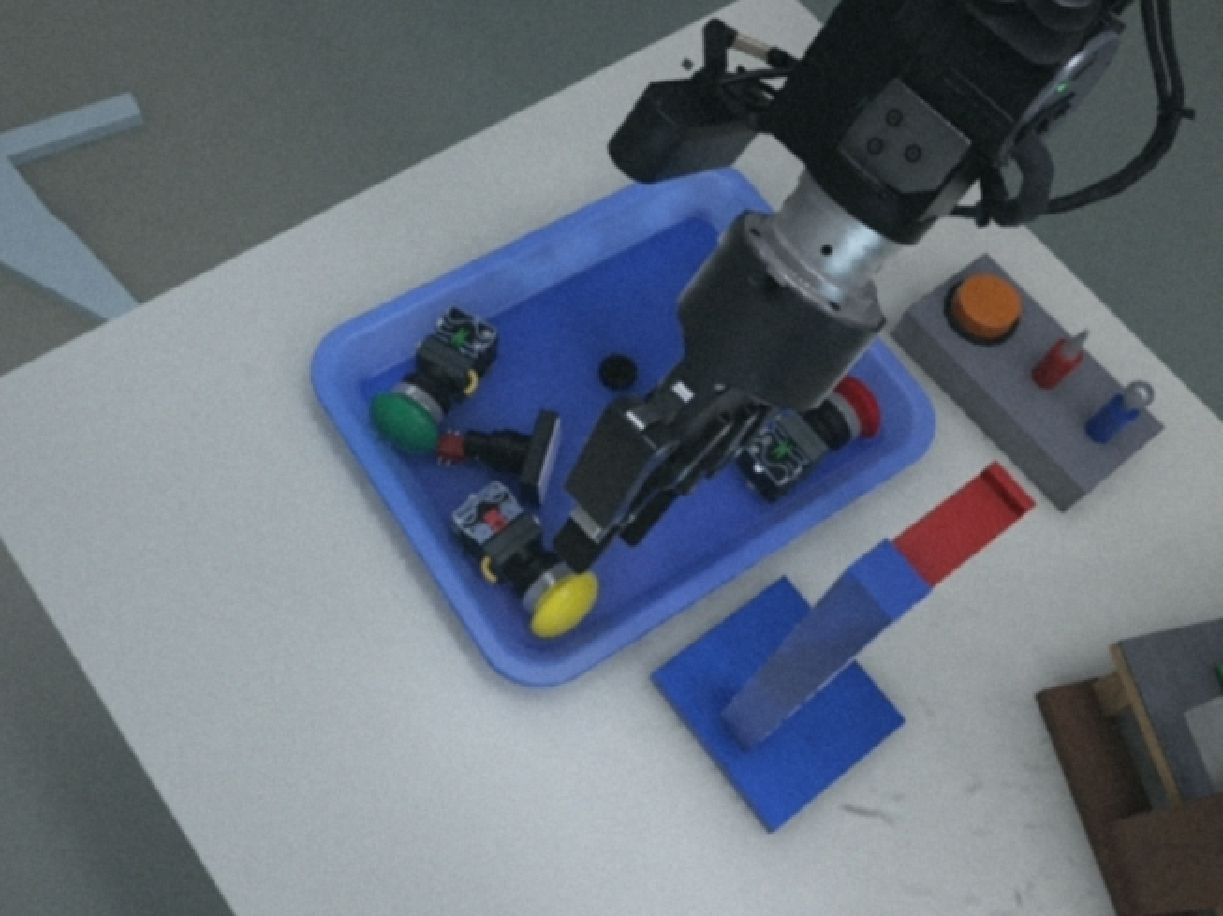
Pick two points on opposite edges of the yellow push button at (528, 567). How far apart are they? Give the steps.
Actual span ≈ 8.3 cm
Edges: (464, 503), (580, 619)
Span in the image = sqrt((580 - 464)^2 + (619 - 503)^2) = 164 px
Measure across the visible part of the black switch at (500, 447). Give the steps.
Actual span ≈ 5.9 cm
Edges: (447, 432), (553, 462)
Span in the image = sqrt((553 - 447)^2 + (462 - 432)^2) = 110 px
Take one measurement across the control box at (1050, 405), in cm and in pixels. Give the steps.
Actual span ≈ 14.3 cm
Edges: (936, 288), (1114, 470)
Span in the image = sqrt((1114 - 936)^2 + (470 - 288)^2) = 255 px
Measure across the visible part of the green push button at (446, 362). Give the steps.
Actual span ≈ 8.5 cm
Edges: (389, 442), (479, 317)
Span in the image = sqrt((479 - 389)^2 + (442 - 317)^2) = 154 px
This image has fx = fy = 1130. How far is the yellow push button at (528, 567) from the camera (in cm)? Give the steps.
Depth = focal length * actual span / span in the image = 1130 * 8.3 / 164 = 57.2 cm
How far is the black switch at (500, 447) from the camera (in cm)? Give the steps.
Depth = focal length * actual span / span in the image = 1130 * 5.9 / 110 = 60.6 cm
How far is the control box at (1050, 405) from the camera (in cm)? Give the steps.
Depth = focal length * actual span / span in the image = 1130 * 14.3 / 255 = 63.4 cm
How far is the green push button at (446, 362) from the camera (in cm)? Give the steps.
Depth = focal length * actual span / span in the image = 1130 * 8.5 / 154 = 62.4 cm
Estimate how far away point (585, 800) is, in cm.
55.0
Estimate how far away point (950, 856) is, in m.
0.559
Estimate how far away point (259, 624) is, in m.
0.567
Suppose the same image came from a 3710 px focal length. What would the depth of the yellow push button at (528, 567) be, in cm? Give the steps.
Depth = focal length * actual span / span in the image = 3710 * 8.3 / 164 = 187.8 cm
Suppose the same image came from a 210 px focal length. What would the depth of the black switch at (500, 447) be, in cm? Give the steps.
Depth = focal length * actual span / span in the image = 210 * 5.9 / 110 = 11.3 cm
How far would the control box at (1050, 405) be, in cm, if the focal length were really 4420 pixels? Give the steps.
Depth = focal length * actual span / span in the image = 4420 * 14.3 / 255 = 247.9 cm
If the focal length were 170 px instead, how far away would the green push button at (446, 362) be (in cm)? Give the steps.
Depth = focal length * actual span / span in the image = 170 * 8.5 / 154 = 9.4 cm
